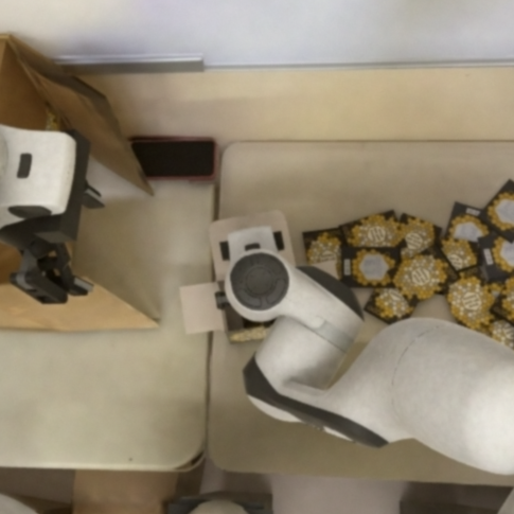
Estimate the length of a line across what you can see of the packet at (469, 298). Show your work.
Actual size ≈ 7.5 cm
Edges: (450, 308), (490, 289)
Size in pixels = √((490 - 450)² + (308 - 289)²) = 44 px
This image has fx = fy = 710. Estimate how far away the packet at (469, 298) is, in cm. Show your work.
Distance = focal length × actual size / size in pixels = 710 × 7.5 / 44 = 121.0 cm
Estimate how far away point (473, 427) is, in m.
0.536
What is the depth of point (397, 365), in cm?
61.9
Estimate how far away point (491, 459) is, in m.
0.537
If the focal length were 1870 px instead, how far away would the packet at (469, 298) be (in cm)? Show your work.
Distance = focal length × actual size / size in pixels = 1870 × 7.5 / 44 = 318.8 cm
